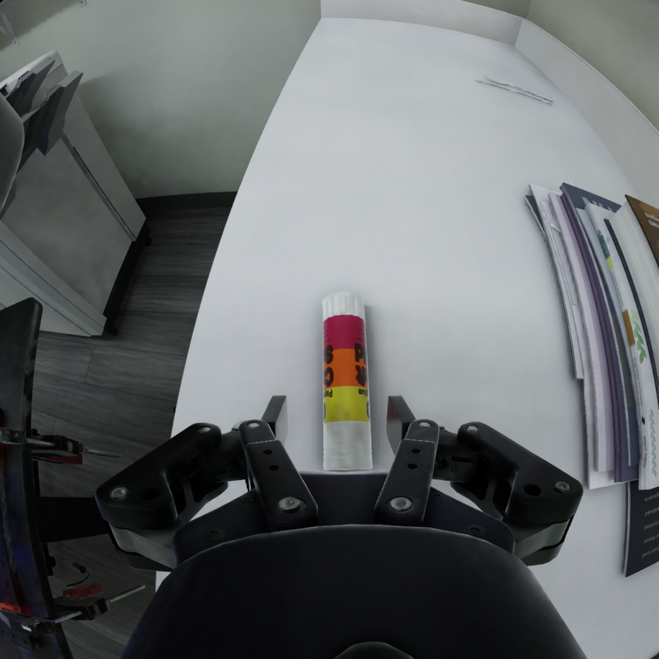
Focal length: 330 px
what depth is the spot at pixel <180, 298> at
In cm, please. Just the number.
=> 125.1
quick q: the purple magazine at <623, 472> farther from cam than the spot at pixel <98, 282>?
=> no
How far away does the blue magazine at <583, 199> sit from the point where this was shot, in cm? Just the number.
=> 25.7
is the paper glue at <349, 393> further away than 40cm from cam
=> no
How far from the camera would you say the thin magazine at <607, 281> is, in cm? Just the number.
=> 21.4
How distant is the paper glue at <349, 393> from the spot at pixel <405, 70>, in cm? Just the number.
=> 56.8
